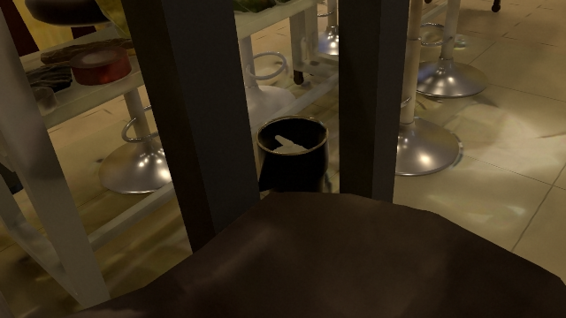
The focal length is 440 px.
Q1. What's the spatial distance between pixel <418, 211> and the black trash bin at <307, 153>?
A1. roughly 0.556 meters

Q2. What's the spatial distance between pixel <190, 108> and pixel <386, 294>?
A2. roughly 0.400 meters

Q3. What's the spatial distance between pixel <342, 134> and pixel <424, 249>?
A3. roughly 0.543 meters

Q4. What's the spatial distance between pixel <261, 260> and pixel <128, 126>?
A4. roughly 0.997 meters

